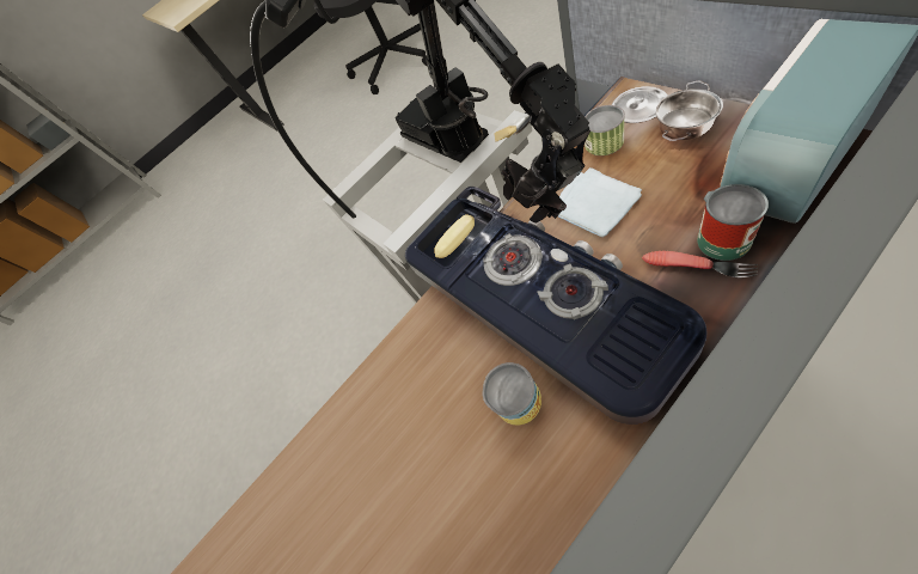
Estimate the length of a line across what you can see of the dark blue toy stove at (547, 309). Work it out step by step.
Actual span ≈ 18.2 cm
Edge pixels: (517, 350), (592, 249)
Span in pixels = √((592 − 517)² + (350 − 249)²) = 126 px
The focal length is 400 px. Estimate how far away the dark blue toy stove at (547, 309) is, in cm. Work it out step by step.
Distance from the camera = focal length × actual span ÷ span in pixels = 400 × 18.2 ÷ 126 = 57.8 cm
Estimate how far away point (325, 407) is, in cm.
62.3
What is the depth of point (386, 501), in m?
0.519
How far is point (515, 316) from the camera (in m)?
0.541
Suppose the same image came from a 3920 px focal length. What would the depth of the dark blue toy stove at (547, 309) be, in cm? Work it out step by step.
Distance from the camera = focal length × actual span ÷ span in pixels = 3920 × 18.2 ÷ 126 = 566.2 cm
